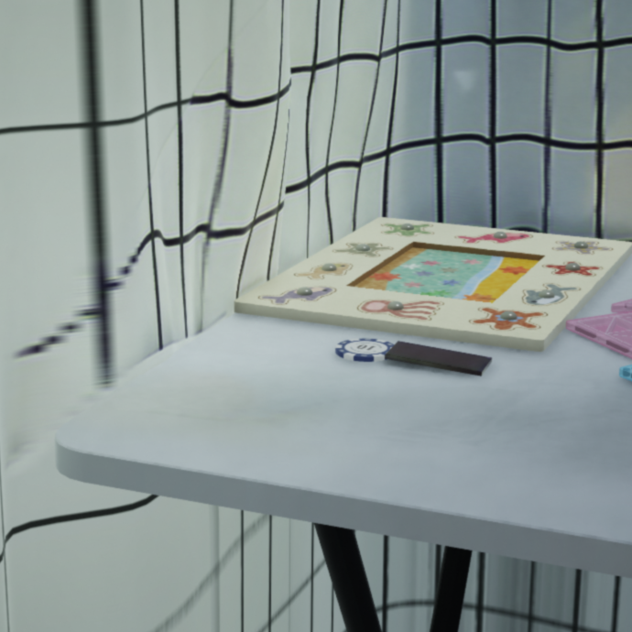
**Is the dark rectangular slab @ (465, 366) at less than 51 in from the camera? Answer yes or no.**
yes

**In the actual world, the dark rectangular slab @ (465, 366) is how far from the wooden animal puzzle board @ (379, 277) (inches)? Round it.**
9

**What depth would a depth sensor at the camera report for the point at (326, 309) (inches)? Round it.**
41

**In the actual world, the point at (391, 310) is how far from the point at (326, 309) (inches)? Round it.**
2

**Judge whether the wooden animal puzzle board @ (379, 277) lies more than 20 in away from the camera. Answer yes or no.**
yes

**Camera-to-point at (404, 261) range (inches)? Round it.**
47

